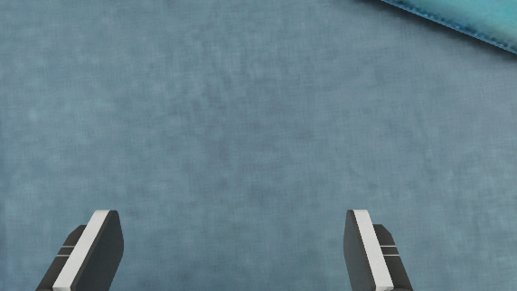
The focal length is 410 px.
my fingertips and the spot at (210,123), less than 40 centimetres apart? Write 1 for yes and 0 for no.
1
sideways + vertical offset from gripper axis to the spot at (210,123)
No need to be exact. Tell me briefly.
Go 3 centimetres to the left and 5 centimetres down.
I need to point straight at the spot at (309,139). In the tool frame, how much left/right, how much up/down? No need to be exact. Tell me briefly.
It's 5 centimetres to the right and 6 centimetres down.
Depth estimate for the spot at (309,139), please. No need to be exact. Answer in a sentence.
Measured from the camera, the spot at (309,139) is 34 centimetres away.
